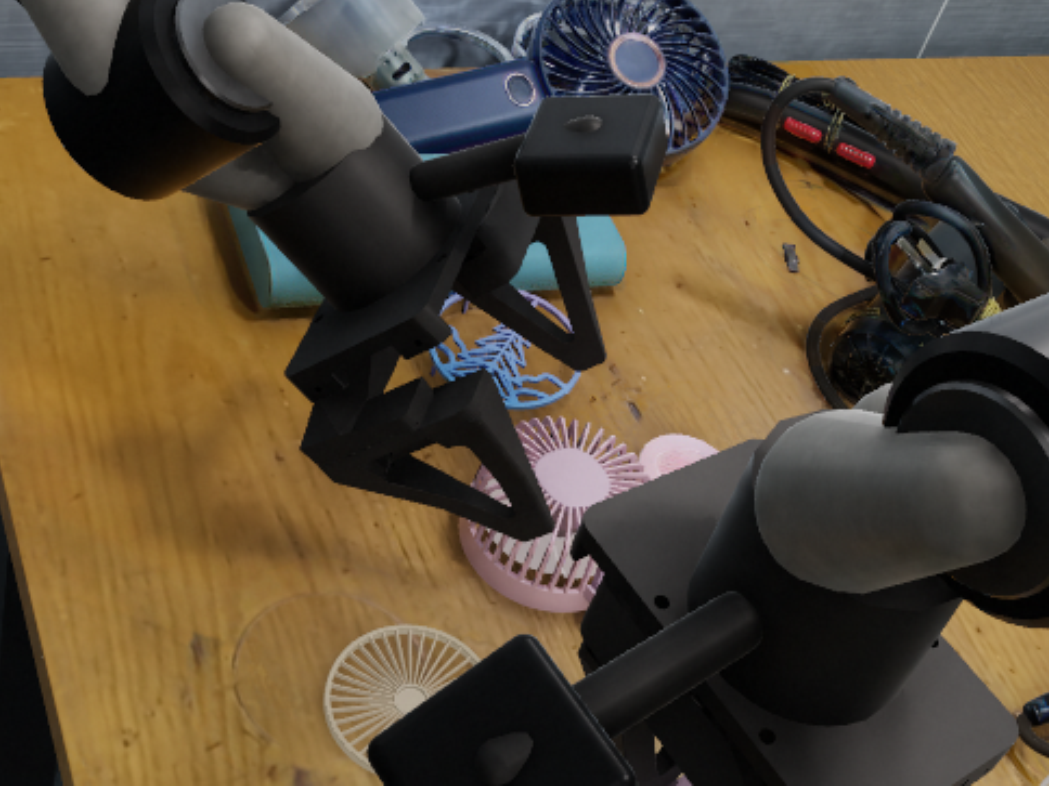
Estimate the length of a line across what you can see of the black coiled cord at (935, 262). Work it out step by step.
Actual size ≈ 5.0 cm
Edge pixels: (878, 286), (983, 244)
Apparent size = √((983 - 878)² + (286 - 244)²) = 113 px
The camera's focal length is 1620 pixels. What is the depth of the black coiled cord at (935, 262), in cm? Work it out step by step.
Distance = focal length × actual size / apparent size = 1620 × 5.0 / 113 = 71.7 cm
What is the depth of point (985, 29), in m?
1.086
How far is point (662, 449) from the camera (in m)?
0.671
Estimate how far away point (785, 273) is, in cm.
81.4
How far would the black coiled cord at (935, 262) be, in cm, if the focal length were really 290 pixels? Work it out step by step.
Distance = focal length × actual size / apparent size = 290 × 5.0 / 113 = 12.8 cm
